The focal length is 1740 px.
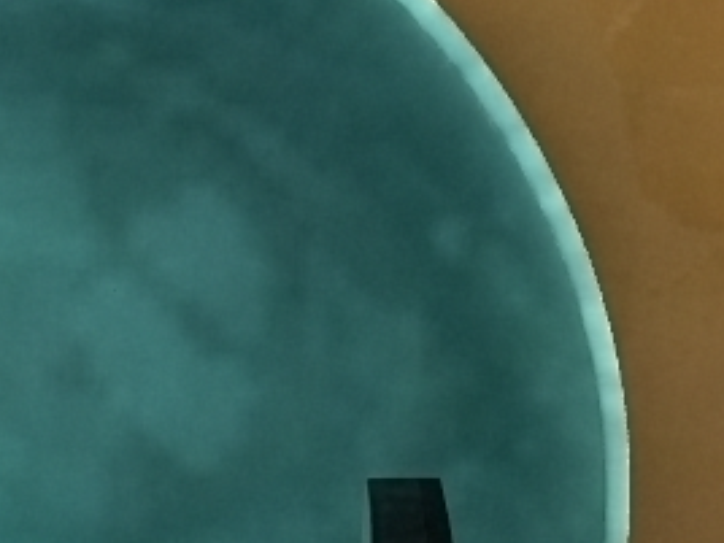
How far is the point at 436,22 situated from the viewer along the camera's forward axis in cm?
18.8

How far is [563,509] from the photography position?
0.228 m

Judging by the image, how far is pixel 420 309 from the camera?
26.0 cm

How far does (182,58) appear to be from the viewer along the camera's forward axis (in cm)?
25.9

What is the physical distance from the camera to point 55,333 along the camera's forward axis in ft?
0.905

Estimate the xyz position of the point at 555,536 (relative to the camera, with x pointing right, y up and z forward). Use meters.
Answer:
(0.025, -0.035, 0.230)

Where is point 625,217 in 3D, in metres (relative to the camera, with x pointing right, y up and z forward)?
(0.039, 0.008, 0.261)

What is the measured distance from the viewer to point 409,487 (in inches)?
6.44

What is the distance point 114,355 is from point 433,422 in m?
0.053

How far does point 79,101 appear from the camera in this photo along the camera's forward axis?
0.870 ft

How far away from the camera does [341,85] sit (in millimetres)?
251

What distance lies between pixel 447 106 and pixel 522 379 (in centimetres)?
4.0

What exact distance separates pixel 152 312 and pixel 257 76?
4.2 centimetres

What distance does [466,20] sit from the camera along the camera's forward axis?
0.845ft

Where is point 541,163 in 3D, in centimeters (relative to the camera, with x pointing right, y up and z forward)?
(1.9, 1.2, 19.0)

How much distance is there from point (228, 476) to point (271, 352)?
22 mm
